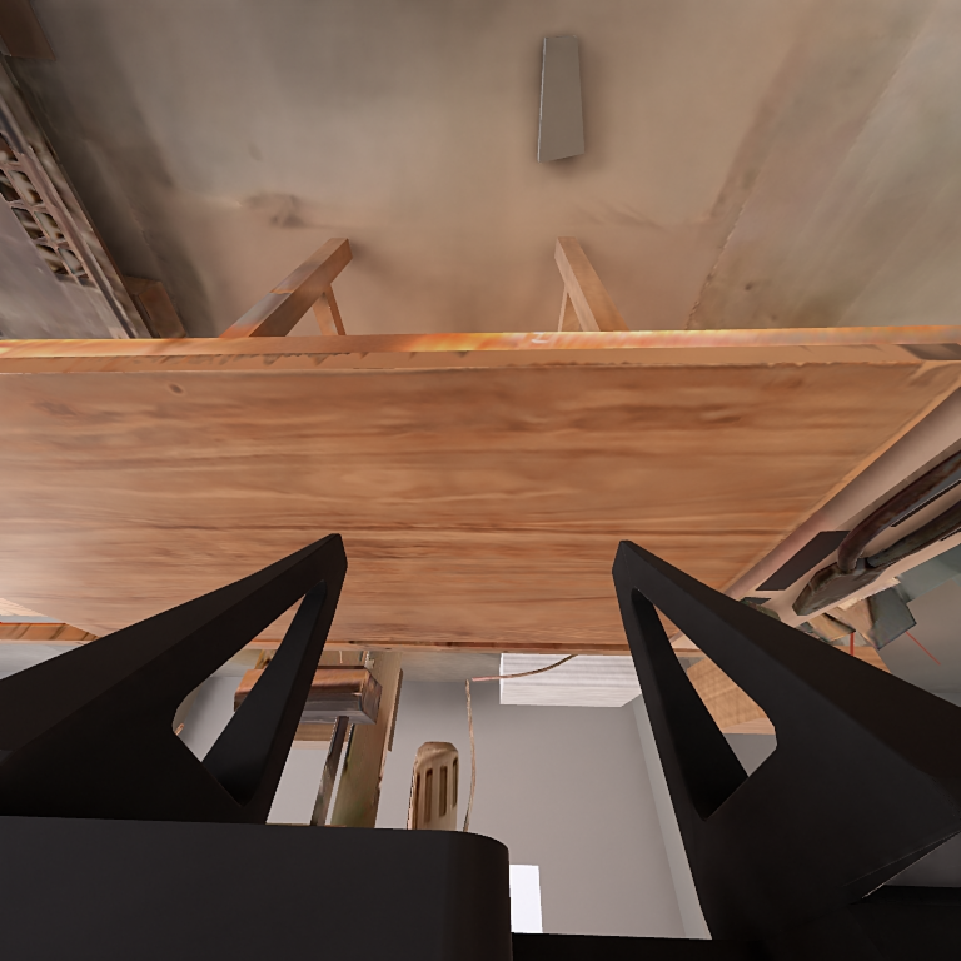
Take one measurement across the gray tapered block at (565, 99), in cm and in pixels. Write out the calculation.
Real size ≈ 7.2 cm
Edges: (540, 99), (581, 99)
Apparent size = 581 - 540 = 41 px
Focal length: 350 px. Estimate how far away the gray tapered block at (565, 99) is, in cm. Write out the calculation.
Depth = focal length × real size / apparent size = 350 × 7.2 / 41 = 61.5 cm
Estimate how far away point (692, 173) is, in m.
0.704
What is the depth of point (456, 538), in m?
0.227
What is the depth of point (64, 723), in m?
0.040
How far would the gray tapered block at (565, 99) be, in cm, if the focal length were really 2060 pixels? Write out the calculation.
Depth = focal length × real size / apparent size = 2060 × 7.2 / 41 = 361.8 cm
